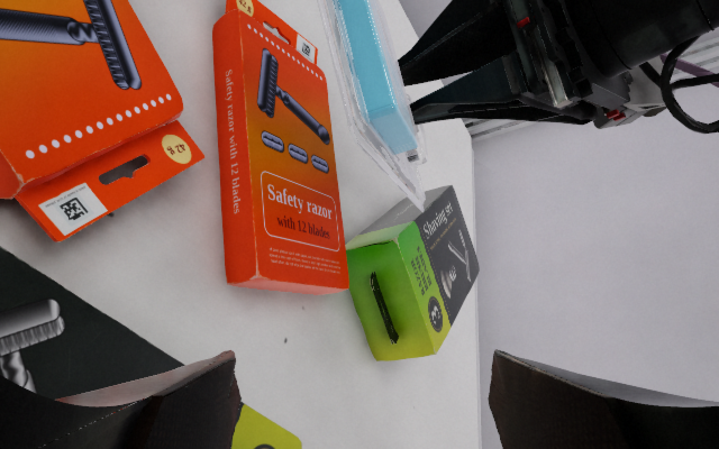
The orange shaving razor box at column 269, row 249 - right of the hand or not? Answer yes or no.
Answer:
no
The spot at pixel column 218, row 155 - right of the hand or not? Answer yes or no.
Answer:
no
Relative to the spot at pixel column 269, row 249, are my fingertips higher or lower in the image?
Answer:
lower
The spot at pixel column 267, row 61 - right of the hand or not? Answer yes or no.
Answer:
no
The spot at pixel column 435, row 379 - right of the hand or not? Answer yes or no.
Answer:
yes
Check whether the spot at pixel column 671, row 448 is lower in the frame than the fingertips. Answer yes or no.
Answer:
yes
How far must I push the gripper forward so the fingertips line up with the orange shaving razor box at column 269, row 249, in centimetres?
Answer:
16
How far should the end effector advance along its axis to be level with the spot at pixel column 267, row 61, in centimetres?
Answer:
26
